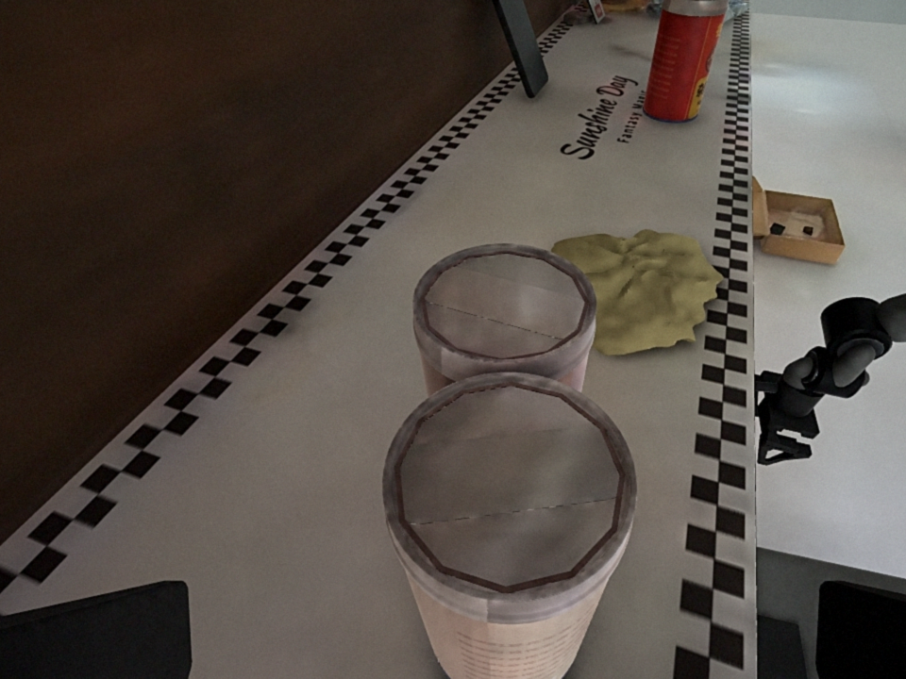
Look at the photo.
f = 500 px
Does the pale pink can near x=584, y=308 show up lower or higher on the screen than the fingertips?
higher
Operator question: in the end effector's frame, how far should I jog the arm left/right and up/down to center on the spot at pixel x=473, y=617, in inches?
left: 0.3 inches, down: 1.0 inches
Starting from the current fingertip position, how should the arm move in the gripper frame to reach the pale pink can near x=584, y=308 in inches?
right: 1.1 inches, up: 1.7 inches, forward: 4.1 inches
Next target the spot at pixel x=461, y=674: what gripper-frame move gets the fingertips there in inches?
left: 0.5 inches, down: 3.1 inches, forward: 3.5 inches
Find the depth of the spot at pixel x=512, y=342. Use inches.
6.4 inches
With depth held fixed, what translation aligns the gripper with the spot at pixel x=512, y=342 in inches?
right: 0.1 inches, up: 1.3 inches
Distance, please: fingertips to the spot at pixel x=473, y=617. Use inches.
1.8 inches
